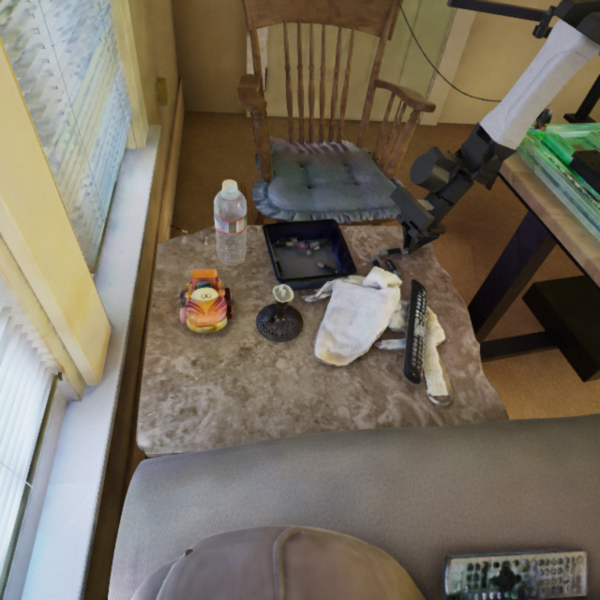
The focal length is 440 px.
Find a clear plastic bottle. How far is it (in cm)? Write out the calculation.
Pixel: (236, 230)
Endpoints: (215, 226), (246, 226)
Size in pixels = 246 - 215 = 31 px
Real size ~ 6.1 cm
Depth = focal length * real size / size in pixels = 440 * 6.1 / 31 = 86.6 cm
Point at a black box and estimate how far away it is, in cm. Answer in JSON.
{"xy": [299, 273], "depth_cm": 93.9}
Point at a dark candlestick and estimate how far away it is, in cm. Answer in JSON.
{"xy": [274, 321], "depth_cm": 84.2}
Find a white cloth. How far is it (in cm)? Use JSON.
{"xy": [342, 330], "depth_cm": 82.8}
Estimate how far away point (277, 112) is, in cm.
244.9
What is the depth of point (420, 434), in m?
0.595
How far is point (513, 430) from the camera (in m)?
0.621
